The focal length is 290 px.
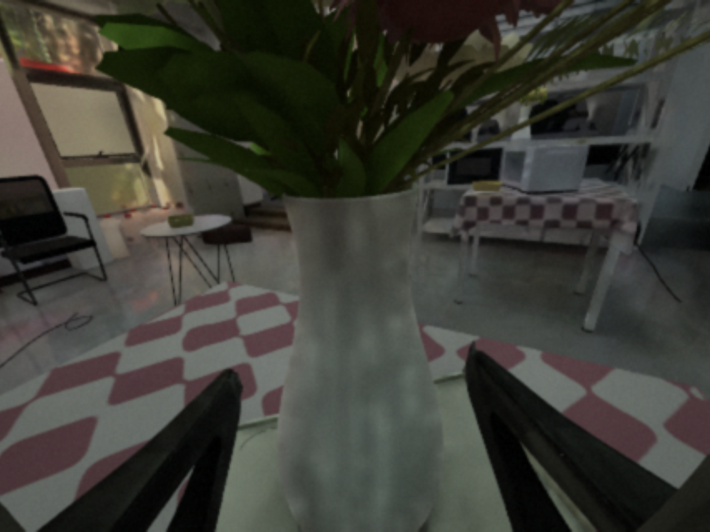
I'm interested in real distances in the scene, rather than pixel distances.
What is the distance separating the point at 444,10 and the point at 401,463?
171mm

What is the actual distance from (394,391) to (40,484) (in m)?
0.391

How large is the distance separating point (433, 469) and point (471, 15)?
0.621 ft

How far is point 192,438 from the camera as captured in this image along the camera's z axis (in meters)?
0.071

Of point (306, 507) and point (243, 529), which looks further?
point (243, 529)

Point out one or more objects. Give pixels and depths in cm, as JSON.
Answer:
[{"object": "round side table", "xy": [216, 221], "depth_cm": 183.6}, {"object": "white vase", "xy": [388, 414], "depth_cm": 12.8}]

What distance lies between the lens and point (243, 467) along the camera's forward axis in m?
0.218

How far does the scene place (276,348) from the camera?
17.94 inches

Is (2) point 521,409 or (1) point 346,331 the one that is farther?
(1) point 346,331

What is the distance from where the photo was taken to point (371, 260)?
112 mm

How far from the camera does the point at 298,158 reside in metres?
0.102

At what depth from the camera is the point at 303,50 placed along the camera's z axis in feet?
0.266

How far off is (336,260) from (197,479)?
0.080 metres

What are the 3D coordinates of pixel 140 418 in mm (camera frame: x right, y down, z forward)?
(-258, 184, 346)

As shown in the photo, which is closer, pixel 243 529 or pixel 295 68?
pixel 295 68

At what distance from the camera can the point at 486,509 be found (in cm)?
18.7

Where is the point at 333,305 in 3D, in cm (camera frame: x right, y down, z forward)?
(-0.9, 1.7, 12.0)

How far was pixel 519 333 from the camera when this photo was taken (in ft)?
5.554
